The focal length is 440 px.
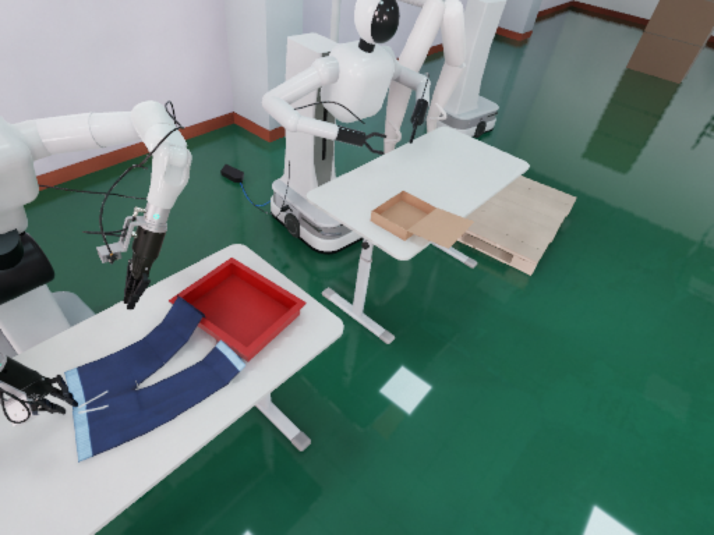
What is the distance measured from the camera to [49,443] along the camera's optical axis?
44.42 inches

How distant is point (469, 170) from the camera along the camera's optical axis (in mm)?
2371

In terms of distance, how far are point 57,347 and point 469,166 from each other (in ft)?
6.588

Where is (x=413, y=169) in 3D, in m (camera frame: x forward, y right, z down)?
(2.321, 0.295, -0.514)

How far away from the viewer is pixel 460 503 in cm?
183.1

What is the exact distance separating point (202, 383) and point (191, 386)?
3.1cm

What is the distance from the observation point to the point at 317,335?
4.814ft

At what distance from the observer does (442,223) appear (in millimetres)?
1878

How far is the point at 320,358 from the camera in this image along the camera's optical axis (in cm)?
227.8

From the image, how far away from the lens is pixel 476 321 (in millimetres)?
2580

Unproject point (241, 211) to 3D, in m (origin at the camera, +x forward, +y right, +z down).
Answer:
(3.110, -0.805, -0.395)

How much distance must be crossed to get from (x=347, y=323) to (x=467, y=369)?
683 mm

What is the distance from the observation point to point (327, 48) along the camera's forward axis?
231.9cm

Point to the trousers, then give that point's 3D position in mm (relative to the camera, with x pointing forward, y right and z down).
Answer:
[122,408], at (1207, -639, 385)

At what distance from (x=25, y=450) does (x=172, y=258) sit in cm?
169.4

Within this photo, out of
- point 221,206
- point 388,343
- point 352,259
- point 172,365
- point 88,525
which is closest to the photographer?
point 88,525

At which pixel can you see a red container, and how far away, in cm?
(230,291), 156.1 cm

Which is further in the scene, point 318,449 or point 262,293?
point 318,449

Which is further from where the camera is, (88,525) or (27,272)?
(27,272)
